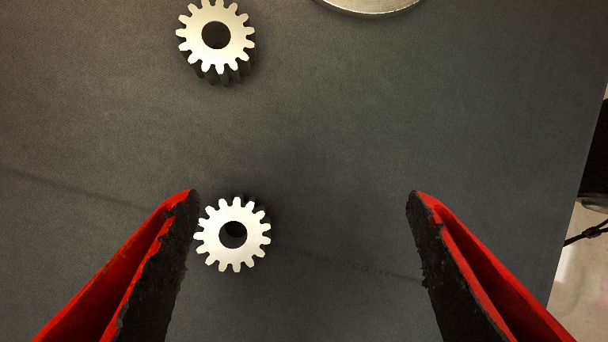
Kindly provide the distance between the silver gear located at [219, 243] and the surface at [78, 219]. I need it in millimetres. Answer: About 89 millimetres
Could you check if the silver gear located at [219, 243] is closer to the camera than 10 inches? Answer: Yes
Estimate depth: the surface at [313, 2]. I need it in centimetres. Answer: About 18.8 centimetres
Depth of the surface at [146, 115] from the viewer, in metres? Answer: About 0.173 metres
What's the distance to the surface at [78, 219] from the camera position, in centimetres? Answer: About 16.7 centimetres
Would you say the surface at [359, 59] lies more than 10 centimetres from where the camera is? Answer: Yes
